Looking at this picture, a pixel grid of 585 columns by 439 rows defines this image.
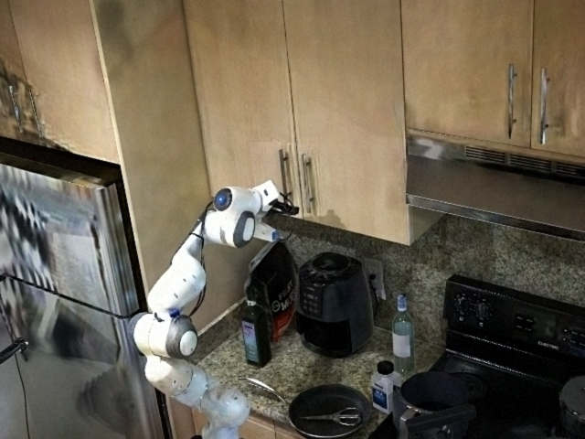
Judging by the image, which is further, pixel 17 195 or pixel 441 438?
pixel 17 195

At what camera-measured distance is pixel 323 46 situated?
280.7 cm

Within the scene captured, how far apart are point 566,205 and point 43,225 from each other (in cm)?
176.0

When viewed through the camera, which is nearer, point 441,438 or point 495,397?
point 441,438

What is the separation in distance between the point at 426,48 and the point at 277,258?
1248 mm

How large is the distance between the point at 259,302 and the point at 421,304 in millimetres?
607

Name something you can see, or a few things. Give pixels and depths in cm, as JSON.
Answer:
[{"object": "kitchen scissors", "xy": [341, 416], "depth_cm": 312.3}, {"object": "pan", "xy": [313, 401], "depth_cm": 322.7}, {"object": "clear bottle", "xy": [406, 352], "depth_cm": 327.2}, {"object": "black air fryer", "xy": [327, 309], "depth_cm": 333.2}, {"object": "freezer door", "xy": [90, 260], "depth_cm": 317.1}, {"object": "dark bottle", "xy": [254, 331], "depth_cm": 335.6}]

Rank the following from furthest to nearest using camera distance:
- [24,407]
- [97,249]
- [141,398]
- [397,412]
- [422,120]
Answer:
[24,407] > [141,398] > [97,249] > [397,412] > [422,120]

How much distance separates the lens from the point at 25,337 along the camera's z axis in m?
3.668

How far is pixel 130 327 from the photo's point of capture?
2.634m

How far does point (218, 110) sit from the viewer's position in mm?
3182

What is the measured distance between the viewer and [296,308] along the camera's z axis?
135.12 inches

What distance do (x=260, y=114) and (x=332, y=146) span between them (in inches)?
11.07

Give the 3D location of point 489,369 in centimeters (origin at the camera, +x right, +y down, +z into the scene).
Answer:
(67.1, 51.2, 321.4)

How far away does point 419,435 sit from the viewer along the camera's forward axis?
2861 mm

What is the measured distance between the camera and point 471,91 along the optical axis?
257.5cm

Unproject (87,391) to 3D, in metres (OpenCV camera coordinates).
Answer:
(-0.774, 0.650, 3.559)

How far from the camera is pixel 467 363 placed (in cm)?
325.7
